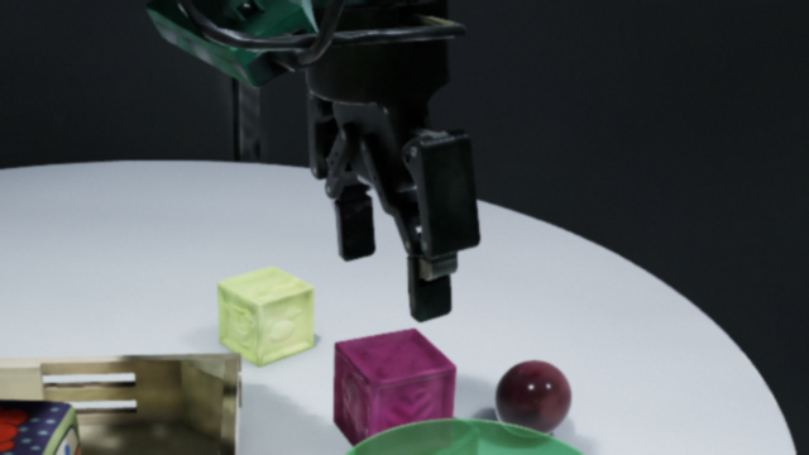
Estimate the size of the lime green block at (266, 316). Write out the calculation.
True span ≈ 7.4 cm
Opposite edges: (218, 316), (313, 316)
Span in pixels = 313 − 218 = 95 px
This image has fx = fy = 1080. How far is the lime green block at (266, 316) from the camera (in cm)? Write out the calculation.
Distance = focal length × true span ÷ span in pixels = 1080 × 7.4 ÷ 95 = 84.1 cm
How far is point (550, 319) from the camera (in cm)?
92.5
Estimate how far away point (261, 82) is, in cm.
45.0
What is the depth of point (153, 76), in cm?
138.9
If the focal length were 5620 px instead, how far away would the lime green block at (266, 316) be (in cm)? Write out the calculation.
Distance = focal length × true span ÷ span in pixels = 5620 × 7.4 ÷ 95 = 437.8 cm
